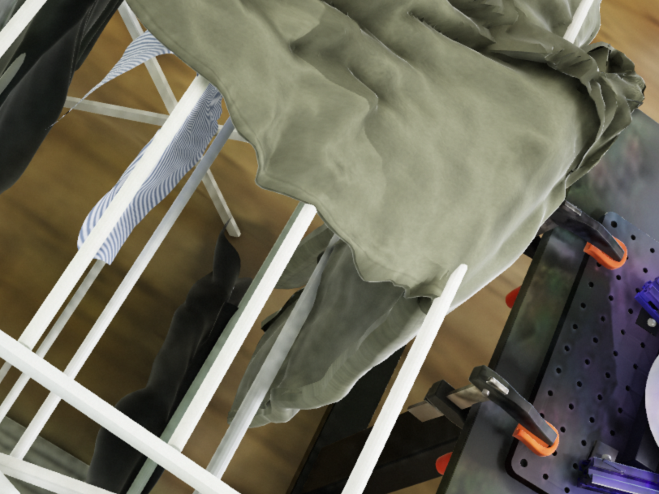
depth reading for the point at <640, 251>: 1.37 metres
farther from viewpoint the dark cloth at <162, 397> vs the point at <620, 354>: the dark cloth at <162, 397>
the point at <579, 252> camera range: 1.35 metres
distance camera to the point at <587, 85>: 0.95 metres
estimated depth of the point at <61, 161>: 1.96 metres
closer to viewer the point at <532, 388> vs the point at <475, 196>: the point at <475, 196>
